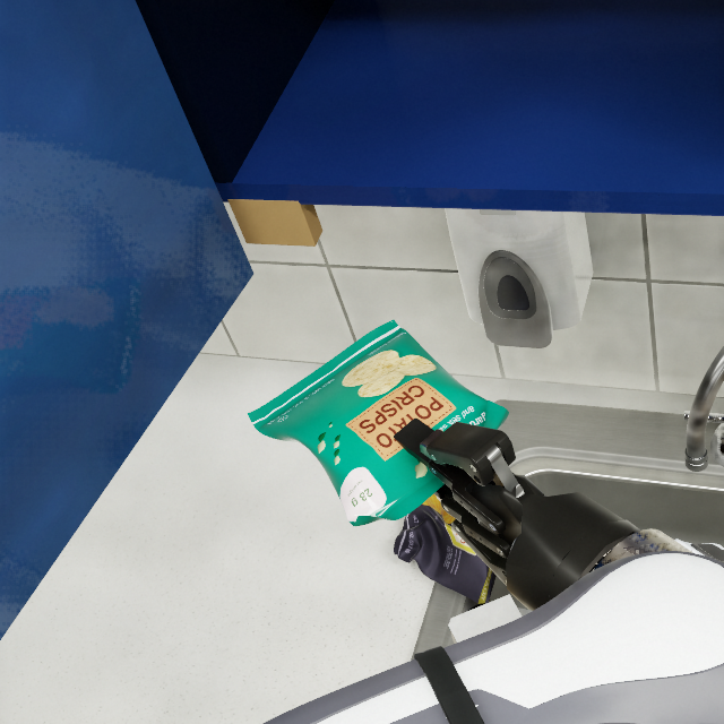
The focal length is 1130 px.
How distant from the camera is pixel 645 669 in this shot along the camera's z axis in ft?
1.44

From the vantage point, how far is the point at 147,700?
52.06 inches

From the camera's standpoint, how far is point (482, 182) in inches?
31.10

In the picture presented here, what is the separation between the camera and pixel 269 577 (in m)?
1.40

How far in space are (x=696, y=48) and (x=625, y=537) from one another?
40.2 cm

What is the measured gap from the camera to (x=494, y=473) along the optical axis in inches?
25.83

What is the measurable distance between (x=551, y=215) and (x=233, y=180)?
0.41 metres

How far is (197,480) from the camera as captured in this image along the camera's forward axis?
152.9 cm

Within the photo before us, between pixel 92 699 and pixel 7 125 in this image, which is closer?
pixel 7 125

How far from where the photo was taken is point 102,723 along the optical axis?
1.32 m

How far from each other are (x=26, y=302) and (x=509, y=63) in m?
0.42

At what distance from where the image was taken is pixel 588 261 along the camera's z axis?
1281 millimetres

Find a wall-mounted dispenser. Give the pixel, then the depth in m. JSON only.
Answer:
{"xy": [525, 324], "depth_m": 1.246}

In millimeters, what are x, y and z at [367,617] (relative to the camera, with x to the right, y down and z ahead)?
(6, 300, 1325)

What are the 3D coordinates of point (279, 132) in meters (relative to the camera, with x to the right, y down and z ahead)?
(-0.065, -0.181, 0.890)

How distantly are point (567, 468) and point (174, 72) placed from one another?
31.28 inches

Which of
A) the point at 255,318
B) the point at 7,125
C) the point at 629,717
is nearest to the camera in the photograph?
the point at 629,717

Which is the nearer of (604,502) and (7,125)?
(7,125)

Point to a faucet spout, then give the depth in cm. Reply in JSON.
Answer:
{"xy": [708, 384], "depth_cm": 105.8}
